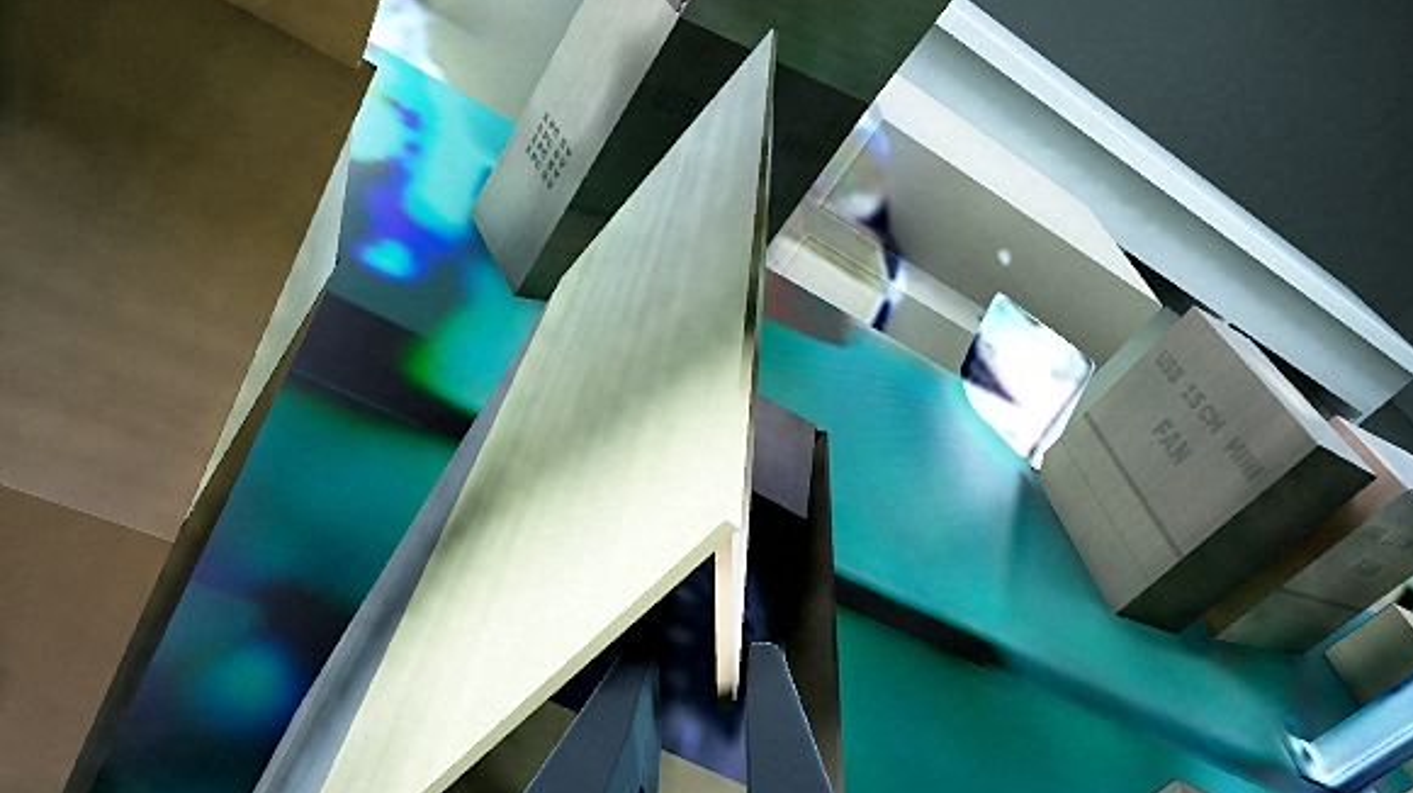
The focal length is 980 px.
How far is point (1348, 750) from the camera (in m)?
0.868
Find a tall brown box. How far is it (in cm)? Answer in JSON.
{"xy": [1192, 526], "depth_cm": 85.2}
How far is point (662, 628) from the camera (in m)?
0.216
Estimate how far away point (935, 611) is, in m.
0.716
